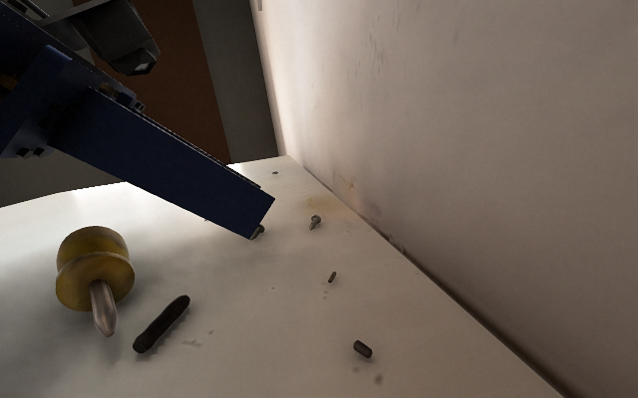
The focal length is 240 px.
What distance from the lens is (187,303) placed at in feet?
0.318

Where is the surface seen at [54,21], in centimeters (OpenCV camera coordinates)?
(-10.4, -7.0, 9.5)

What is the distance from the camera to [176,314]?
9.1 cm

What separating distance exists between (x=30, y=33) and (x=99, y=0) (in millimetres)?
36

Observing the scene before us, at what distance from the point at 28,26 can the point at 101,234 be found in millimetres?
95

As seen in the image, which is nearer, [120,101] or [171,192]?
[171,192]

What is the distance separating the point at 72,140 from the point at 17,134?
19 mm

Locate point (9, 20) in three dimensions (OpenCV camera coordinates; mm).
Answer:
(-88, -51, 68)

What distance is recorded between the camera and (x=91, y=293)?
0.095m

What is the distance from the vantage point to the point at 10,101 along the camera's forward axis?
0.072m

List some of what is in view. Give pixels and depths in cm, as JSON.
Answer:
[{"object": "small black rod", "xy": [147, 335], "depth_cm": 7.9}, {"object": "stubby dirty yellow screwdriver", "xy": [94, 269], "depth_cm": 10.1}]

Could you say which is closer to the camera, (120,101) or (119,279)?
(119,279)

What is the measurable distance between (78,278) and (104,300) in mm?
23

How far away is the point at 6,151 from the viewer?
75mm

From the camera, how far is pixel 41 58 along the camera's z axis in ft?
0.238

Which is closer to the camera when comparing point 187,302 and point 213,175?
point 187,302

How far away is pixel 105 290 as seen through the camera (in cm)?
9.5

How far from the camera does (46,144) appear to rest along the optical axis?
9.0cm
